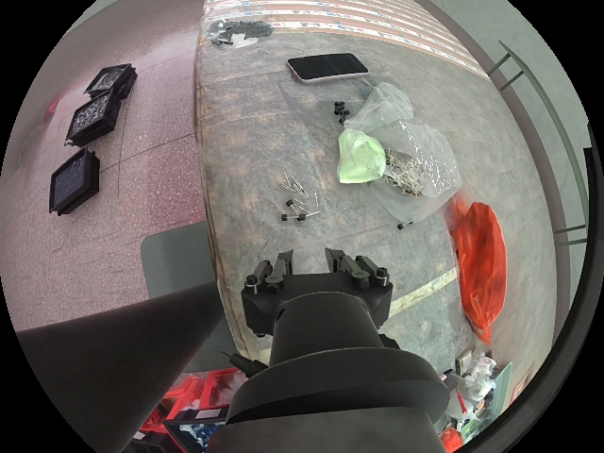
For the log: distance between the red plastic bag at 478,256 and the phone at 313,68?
17.8 in
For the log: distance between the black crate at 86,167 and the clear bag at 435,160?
63.0 in
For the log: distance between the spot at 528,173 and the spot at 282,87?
35.3 in
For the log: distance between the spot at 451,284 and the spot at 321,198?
10.9 in
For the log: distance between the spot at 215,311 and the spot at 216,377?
29.8 in
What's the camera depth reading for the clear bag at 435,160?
8.2 in
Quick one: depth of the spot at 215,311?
16.6 in
